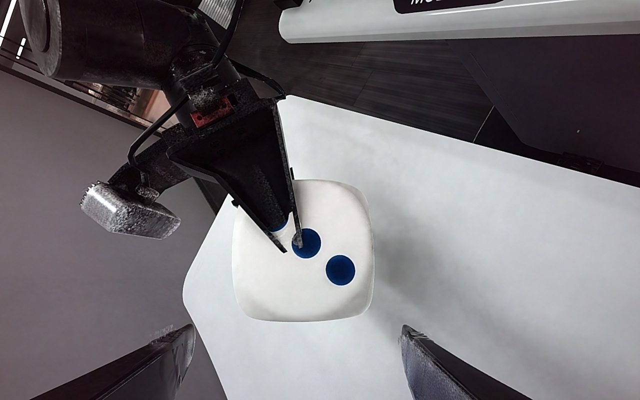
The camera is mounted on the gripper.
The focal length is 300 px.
depth at the white die located at column 322, row 294 - 16 cm
est. distance the spot at column 50, row 368 to the spot at column 508, row 10 - 99 cm
the spot at column 508, row 10 observed depth - 21 cm
